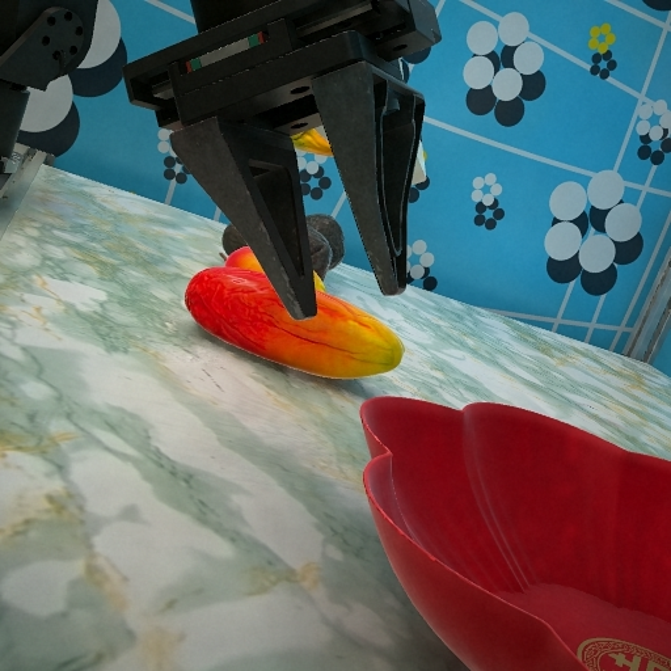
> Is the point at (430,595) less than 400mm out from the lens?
yes
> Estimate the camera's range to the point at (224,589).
287mm
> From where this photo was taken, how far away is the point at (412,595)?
251mm
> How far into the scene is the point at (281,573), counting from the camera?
309mm
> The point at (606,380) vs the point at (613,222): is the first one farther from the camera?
no
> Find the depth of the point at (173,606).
268mm
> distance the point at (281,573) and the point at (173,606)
49mm
